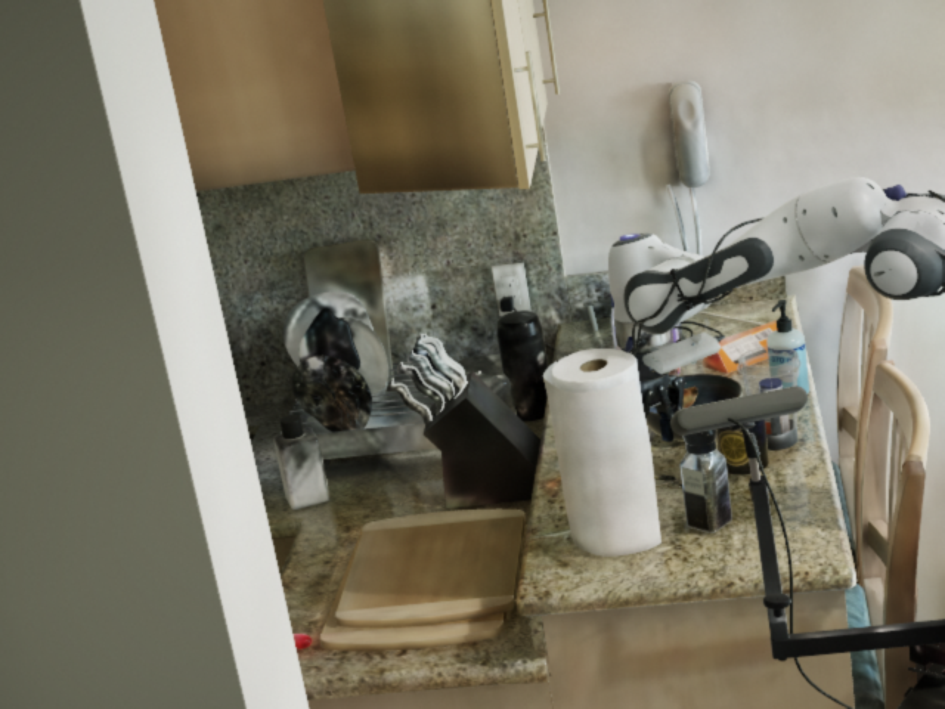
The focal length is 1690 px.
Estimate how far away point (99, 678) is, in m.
1.104
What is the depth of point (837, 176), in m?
3.473
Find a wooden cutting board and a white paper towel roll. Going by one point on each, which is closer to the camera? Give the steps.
Wooden cutting board: pixel (456, 553), depth ≈ 288.3 cm
White paper towel roll: pixel (589, 455), depth ≈ 255.7 cm
Compare the depths: 255.7 < 288.3
Closer: white paper towel roll
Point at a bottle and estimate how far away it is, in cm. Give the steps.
Location: (309, 476)
Edge pixels: (295, 438), (310, 504)
Size in the image = √((310 - 295)² + (504 - 438)²) = 68 px
Real size ≈ 13.5 cm
Depth = focal length · real size / size in the image = 1690 · 13.5 / 68 = 335.5 cm
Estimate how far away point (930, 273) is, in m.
2.345
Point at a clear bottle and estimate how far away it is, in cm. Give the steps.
Location: (705, 471)
Edge pixels: (683, 494), (729, 489)
Size in the image = √((729 - 683)² + (494 - 489)²) = 46 px
Real size ≈ 7.1 cm
Depth = focal length · real size / size in the image = 1690 · 7.1 / 46 = 260.8 cm
